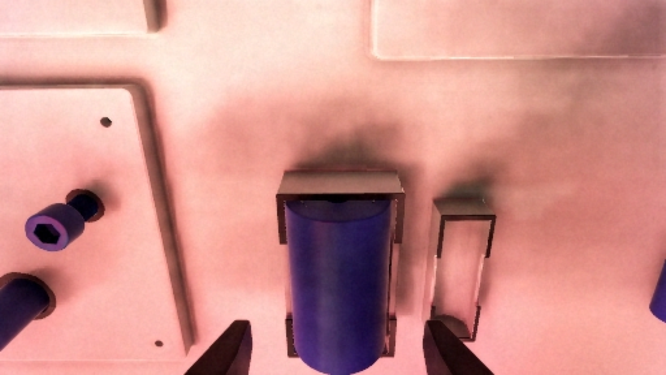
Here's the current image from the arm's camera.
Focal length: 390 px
(1) Before grasping the large blue cylinder seen at (333, 264), what lateral and vertical alignment move is needed?
Solution: left by 0.1 cm / up by 1.8 cm
(2) left shift needed to align gripper with the surface at (4, 65)?
Solution: yep
(3) How far left or right of the fingertips is the surface at (612, 241)?
Solution: right by 10.4 cm
